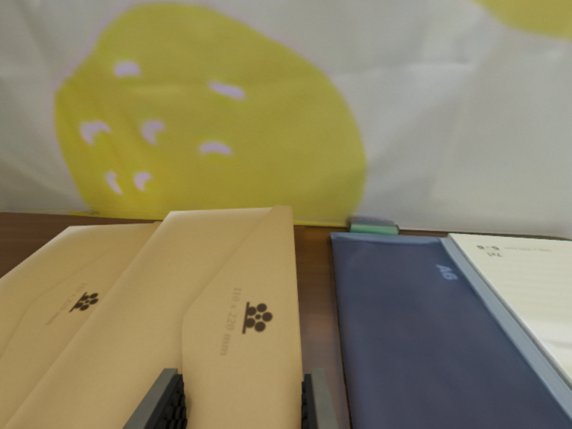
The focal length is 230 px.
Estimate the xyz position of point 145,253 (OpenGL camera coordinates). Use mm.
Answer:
(-95, -27, -157)

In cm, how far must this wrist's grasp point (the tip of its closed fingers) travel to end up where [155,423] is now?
2.8

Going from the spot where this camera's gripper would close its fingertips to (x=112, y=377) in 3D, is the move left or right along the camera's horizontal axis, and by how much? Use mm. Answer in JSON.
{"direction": "left", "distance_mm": 56}

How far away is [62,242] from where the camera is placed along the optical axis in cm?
22.7

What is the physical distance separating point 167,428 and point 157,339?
0.157 ft

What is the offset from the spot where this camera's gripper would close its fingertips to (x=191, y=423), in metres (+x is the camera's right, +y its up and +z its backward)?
(-0.018, -0.009, 0.000)

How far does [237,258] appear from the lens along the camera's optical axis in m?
0.145

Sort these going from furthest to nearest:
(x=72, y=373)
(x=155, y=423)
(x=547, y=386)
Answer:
(x=547, y=386) > (x=72, y=373) > (x=155, y=423)

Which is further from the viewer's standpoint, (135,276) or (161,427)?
(135,276)

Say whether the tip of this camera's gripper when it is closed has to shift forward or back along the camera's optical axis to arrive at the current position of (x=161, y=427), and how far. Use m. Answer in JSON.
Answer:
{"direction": "back", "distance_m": 0.016}

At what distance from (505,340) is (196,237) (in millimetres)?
206

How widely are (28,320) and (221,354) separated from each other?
15.2 cm

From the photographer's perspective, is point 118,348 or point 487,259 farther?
point 487,259

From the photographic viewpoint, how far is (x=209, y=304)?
0.386 feet

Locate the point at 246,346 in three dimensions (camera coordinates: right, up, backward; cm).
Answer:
(-1.7, -5.8, -10.0)

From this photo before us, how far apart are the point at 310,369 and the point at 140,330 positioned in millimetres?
85

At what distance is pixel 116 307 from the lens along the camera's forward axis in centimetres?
12.2

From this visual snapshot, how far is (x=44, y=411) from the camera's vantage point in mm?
85

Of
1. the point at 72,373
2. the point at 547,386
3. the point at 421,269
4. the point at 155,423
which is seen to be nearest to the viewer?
the point at 155,423

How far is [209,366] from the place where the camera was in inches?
3.69

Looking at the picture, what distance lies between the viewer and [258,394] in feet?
0.282

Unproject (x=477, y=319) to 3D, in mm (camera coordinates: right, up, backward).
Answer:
(123, -67, -148)

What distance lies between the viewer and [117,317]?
117mm

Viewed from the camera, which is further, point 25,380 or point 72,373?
point 25,380

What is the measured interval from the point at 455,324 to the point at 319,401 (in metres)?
0.126

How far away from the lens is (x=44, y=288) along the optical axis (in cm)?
17.8

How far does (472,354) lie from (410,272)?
0.207 ft
